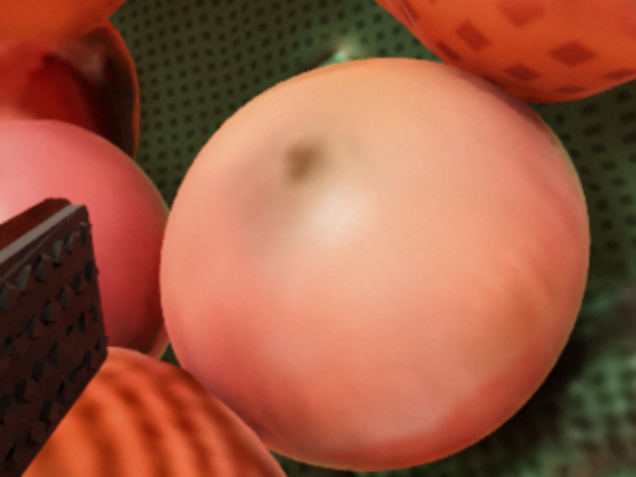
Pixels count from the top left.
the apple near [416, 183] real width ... 7.2 cm
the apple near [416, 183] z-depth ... 9.4 cm
